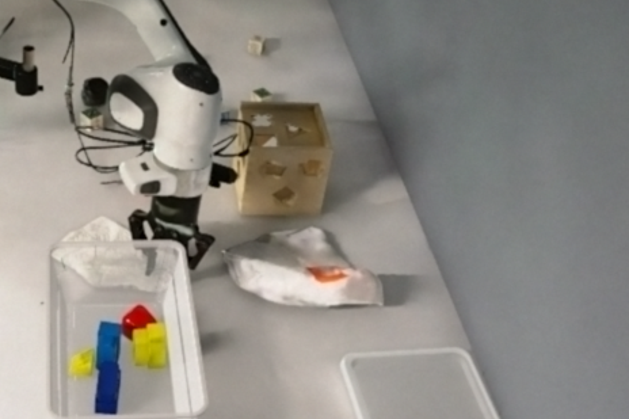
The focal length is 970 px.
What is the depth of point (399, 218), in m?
1.70
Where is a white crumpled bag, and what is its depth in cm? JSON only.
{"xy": [288, 255], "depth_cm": 160.3}
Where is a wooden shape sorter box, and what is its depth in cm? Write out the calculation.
Location: (294, 163)
Opposite edges: (280, 214), (284, 101)
Apparent span = √((284 - 280)² + (214 - 101)²) = 113 px
True span ≈ 19.6 cm
Depth = focal length · true span / apparent span = 970 · 19.6 / 113 = 168.2 cm
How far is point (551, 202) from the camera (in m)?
1.23
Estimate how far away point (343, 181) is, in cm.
177.2
